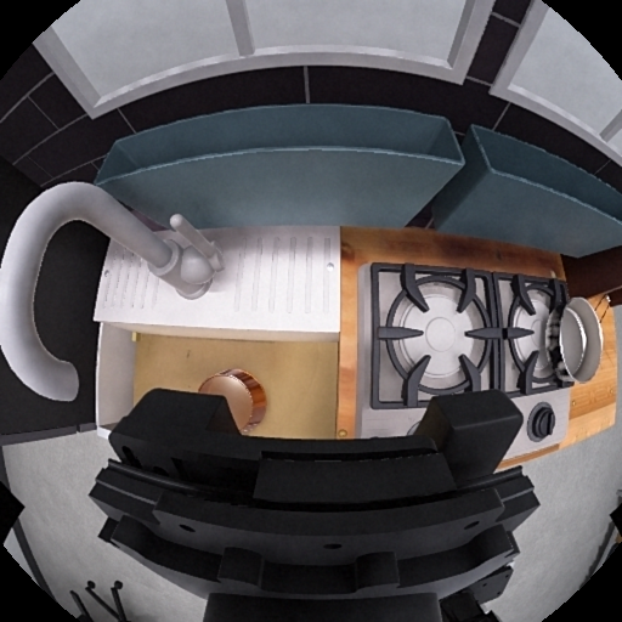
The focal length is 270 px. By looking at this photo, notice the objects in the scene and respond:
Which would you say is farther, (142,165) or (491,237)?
(491,237)

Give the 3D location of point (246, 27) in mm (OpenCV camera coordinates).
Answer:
(-34, -150, 80)

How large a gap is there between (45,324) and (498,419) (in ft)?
1.26

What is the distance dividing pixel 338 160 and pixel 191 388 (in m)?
0.36

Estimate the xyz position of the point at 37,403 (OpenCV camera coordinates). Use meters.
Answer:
(-0.314, 0.107, 0.175)

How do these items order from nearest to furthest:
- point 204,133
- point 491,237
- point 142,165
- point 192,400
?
point 192,400
point 204,133
point 142,165
point 491,237

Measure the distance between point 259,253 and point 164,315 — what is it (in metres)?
0.14

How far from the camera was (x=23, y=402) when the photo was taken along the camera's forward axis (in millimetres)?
156

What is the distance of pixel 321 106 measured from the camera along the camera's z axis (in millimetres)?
137

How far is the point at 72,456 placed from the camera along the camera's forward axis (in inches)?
30.21

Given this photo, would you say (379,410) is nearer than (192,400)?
No

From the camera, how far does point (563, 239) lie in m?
0.19

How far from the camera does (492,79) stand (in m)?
0.09

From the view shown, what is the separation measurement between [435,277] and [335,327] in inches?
4.56

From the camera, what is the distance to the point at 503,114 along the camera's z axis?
115mm

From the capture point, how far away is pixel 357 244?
291 mm

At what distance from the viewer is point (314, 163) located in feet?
0.47

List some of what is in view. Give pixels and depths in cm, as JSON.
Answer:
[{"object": "tap lever", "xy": [191, 232], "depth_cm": 18.3}, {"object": "tap spout", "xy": [64, 202], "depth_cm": 9.2}, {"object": "knob", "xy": [539, 417], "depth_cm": 21.5}]
